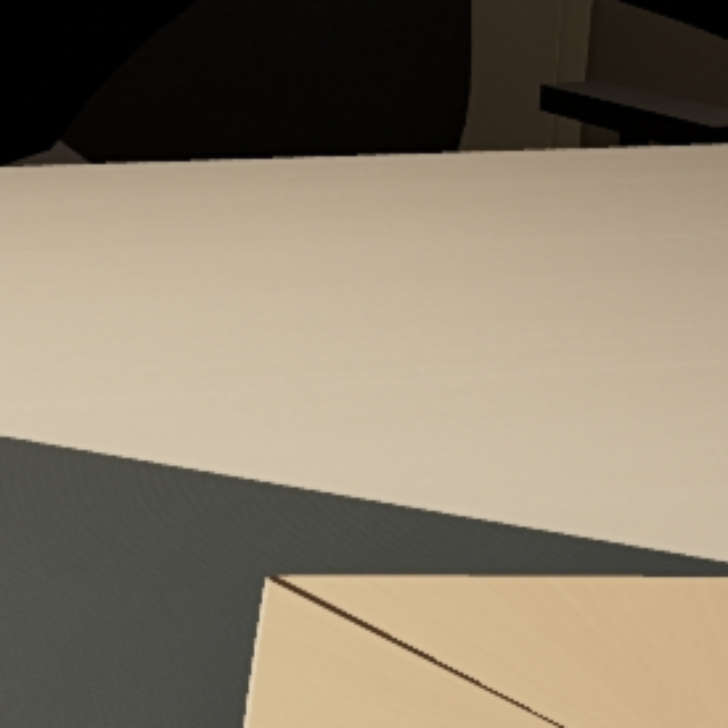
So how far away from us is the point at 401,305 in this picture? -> 29.7 centimeters
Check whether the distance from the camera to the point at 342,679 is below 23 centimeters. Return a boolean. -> true
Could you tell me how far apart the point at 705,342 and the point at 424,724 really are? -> 20.3 centimeters
